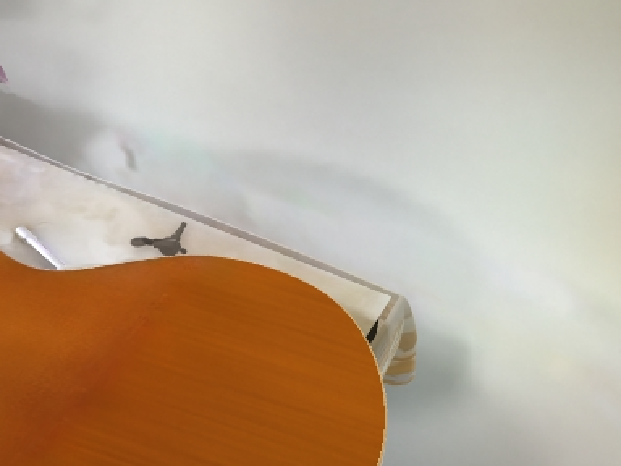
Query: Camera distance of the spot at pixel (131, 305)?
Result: 119.0 cm
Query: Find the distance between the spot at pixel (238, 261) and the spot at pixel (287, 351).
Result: 10.4 cm
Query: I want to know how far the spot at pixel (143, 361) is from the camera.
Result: 114.8 cm
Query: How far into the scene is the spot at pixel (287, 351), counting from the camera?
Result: 116.1 cm
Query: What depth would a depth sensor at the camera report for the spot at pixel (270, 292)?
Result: 120.6 cm
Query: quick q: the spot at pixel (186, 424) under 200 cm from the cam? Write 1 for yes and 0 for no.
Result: 1
